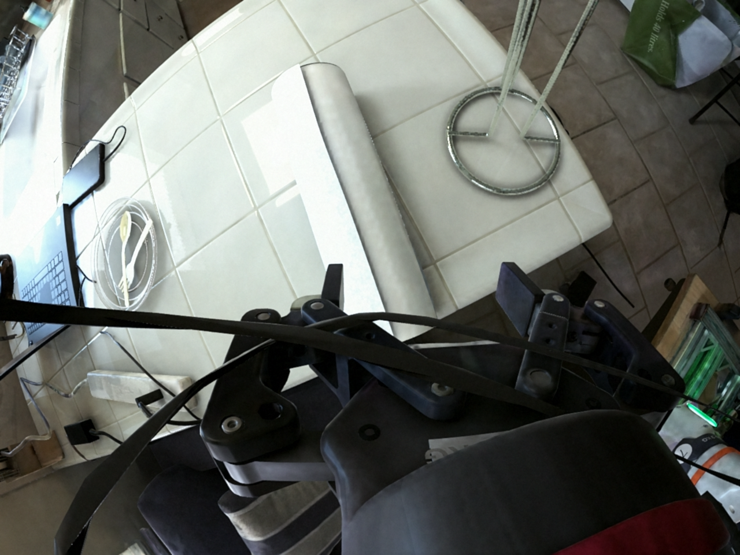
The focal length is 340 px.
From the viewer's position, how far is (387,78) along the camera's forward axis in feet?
1.15

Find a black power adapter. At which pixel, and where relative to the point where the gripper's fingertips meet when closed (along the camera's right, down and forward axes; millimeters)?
[74,430], offset (-637, 320, 285)

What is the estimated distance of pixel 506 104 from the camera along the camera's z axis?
12.76 inches

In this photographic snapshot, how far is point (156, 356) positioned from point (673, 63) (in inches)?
79.89

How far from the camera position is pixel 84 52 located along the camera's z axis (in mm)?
614

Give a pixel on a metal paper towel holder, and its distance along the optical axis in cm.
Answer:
(513, 70), 19.3 cm

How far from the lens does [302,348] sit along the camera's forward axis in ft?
0.39

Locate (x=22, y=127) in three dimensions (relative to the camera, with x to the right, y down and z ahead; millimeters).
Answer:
(-1322, -571, 701)

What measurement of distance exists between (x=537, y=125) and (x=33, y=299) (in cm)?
98.6

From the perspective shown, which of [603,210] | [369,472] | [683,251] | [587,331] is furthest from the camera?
[683,251]

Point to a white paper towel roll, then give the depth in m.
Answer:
(373, 255), 0.277 m

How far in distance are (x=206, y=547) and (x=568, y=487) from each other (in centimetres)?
106.7

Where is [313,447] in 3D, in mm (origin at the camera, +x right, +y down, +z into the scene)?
(-14, 41, 74)

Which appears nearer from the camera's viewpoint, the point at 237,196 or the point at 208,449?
the point at 208,449

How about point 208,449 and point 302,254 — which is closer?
point 208,449

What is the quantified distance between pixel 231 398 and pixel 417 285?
0.743ft

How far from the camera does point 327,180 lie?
10.95 inches

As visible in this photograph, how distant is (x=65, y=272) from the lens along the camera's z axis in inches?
17.84

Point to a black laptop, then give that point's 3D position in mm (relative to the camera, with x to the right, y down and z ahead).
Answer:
(54,255), at (-625, -43, 462)

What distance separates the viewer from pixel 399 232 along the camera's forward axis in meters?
0.29

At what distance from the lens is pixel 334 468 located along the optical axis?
66 millimetres
